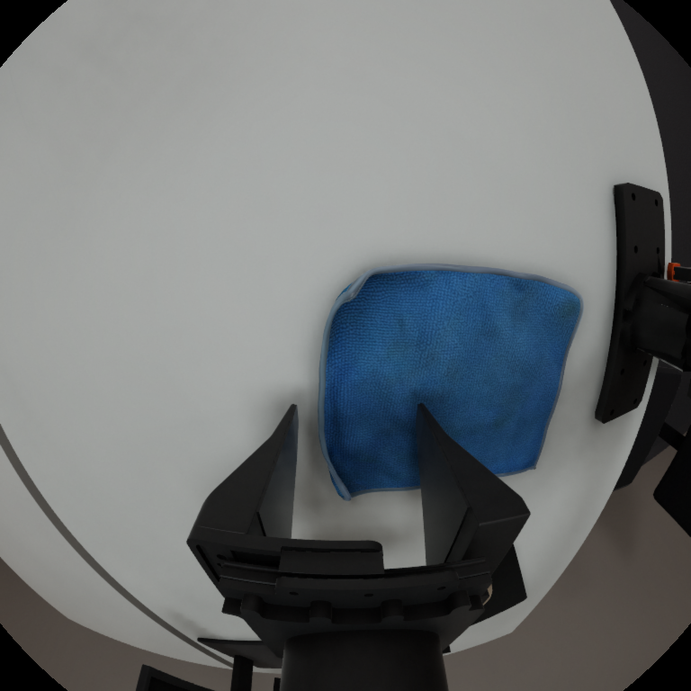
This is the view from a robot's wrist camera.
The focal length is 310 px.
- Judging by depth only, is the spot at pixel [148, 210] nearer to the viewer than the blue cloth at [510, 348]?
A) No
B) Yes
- B
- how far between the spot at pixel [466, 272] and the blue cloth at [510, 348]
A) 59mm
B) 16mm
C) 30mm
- A
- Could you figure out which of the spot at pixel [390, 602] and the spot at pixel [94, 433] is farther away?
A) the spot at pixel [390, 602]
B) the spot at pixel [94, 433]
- B
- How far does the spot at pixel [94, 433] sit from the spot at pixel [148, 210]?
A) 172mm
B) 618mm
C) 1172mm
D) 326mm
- A
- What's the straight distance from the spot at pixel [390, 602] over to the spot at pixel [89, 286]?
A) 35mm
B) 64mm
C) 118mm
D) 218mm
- D
